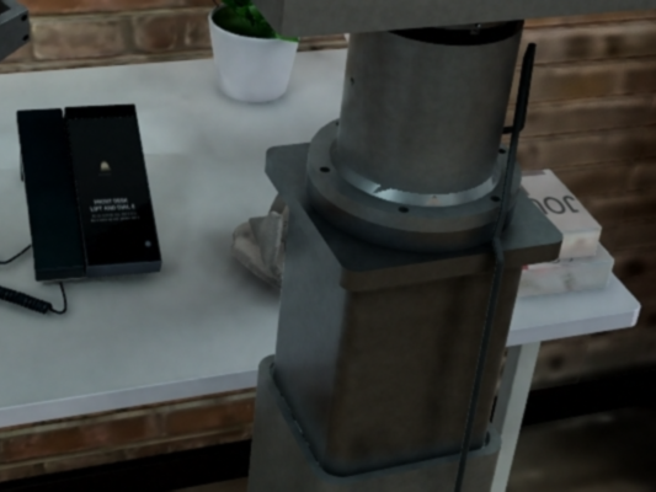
The black telephone at [52, 241] sits 4.1 feet from the camera.
The spot at [40, 20] sits 5.2 feet from the camera.
The spot at [643, 353] sits 7.6 feet from the camera.
The spot at [529, 452] sits 7.4 feet from the camera.
The spot at [355, 468] sits 2.9 feet from the camera.
The spot at [624, 171] sits 6.8 feet from the camera.
The distance from the camera to the spot at [561, 460] is 7.3 feet.
